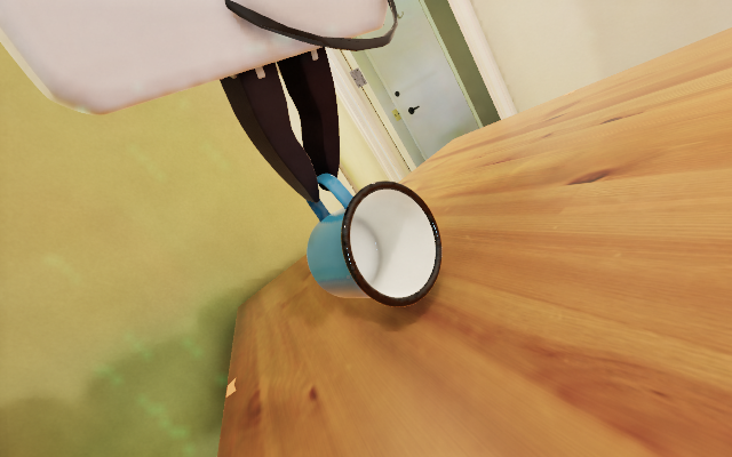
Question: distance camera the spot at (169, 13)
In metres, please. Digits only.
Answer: 0.101

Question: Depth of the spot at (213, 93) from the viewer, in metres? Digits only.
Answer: 0.568

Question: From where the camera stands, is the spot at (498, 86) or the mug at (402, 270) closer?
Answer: mug at (402, 270)

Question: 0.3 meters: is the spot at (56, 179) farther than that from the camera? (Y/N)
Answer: Y

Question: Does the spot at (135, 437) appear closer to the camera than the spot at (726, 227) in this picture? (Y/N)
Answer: N

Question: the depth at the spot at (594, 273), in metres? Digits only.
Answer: 0.155

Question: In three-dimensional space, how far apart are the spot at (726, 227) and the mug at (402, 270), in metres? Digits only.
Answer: 0.186

